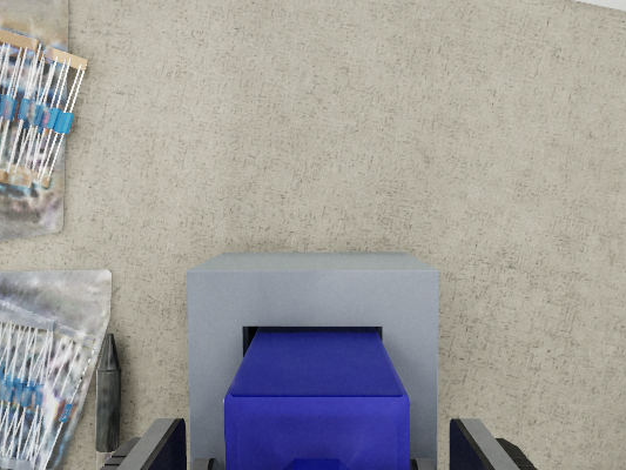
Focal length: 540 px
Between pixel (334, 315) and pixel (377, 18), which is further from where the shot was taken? pixel (377, 18)
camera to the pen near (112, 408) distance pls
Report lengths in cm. 25.8
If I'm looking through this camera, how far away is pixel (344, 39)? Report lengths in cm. 25.8
